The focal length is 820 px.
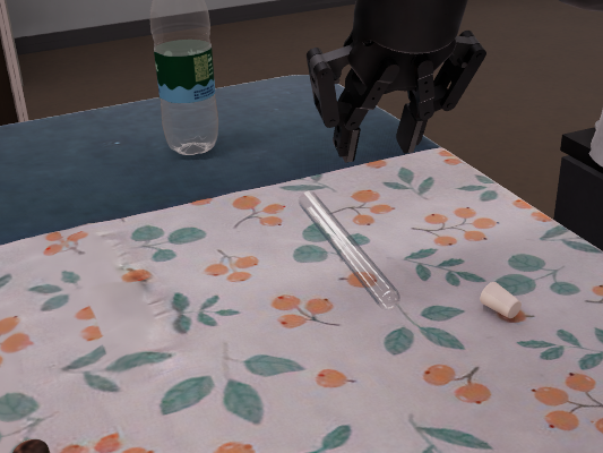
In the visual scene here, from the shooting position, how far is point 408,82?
0.612 metres

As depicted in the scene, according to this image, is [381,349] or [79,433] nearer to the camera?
[79,433]

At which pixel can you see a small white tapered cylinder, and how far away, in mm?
(493, 292), 650 mm

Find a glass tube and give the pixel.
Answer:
[335, 234]

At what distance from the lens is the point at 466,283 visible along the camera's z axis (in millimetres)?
696

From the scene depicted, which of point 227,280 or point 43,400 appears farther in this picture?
point 227,280

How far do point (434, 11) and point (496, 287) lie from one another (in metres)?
0.233

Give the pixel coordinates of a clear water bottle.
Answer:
[183,68]

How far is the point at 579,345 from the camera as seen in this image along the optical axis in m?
0.616

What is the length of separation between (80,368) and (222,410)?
4.81 inches

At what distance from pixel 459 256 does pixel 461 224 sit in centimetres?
5.9

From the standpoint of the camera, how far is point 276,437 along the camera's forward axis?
0.538 meters

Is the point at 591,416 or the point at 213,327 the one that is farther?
the point at 213,327

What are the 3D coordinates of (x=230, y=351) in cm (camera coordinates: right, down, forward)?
(-5.4, 9.5, 62.1)

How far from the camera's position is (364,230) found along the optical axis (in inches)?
30.78

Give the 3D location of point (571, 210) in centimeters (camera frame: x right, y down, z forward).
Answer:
(30.3, -1.8, 92.1)

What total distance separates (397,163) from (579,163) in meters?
0.198

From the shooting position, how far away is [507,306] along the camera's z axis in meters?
0.641

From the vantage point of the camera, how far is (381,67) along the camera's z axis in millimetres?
586

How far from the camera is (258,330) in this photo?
0.644 meters
